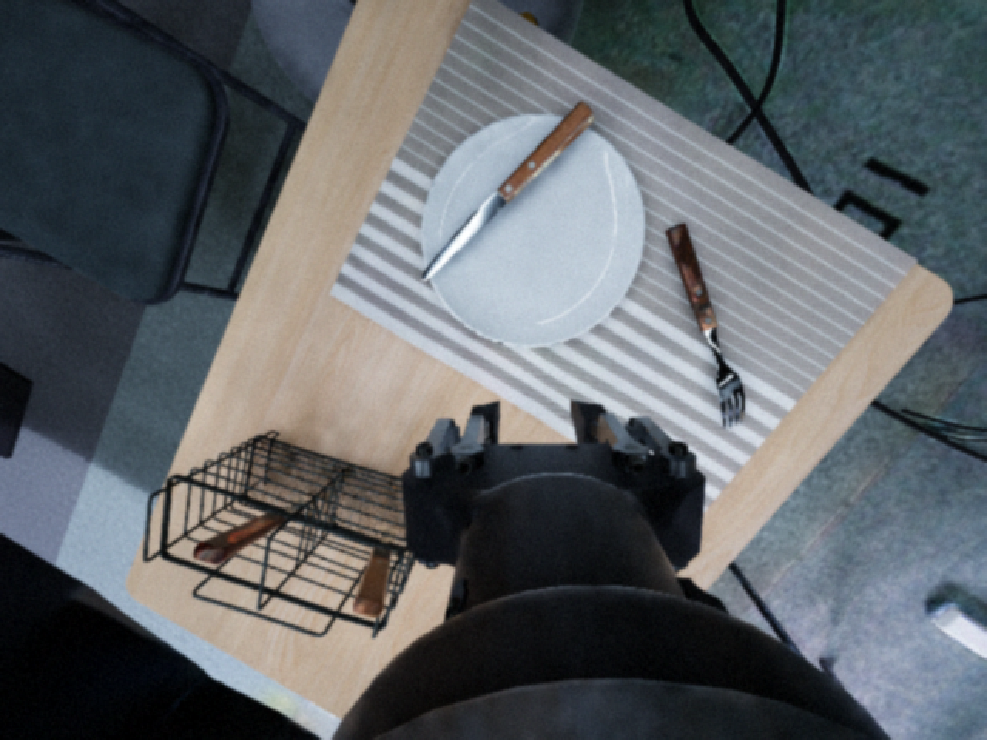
how far is the black wire cutlery basket near (377, 629) in front of gripper along the direction its pointing
around 2.4 cm
Does the brown wooden handled knife near (545, 150) lie closer than 10 cm to the tips of the claw? True or false?
false
Please report the left/right offset of the surface at (293, 195) from the gripper.
23.5 cm to the left
how much sideways and how much vertical for the gripper to target the black wire cutlery basket near (377, 629)
11.7 cm to the left / 19.1 cm down
What two moves in the plane perpendicular to the gripper's axis would put the TCP in line with the dark brown handled fork near (685, 258)?
13.9 cm to the right / 9.8 cm up
How much should the claw move across and up or down to aim at the surface at (503, 333)?
2.4 cm to the left / 2.9 cm up
Which direction and how far sideways to align the fingertips with the surface at (932, 275)?
35.4 cm to the right
Vertical misalignment, gripper frame, to the surface at (293, 195): how much and which way?
16.4 cm up
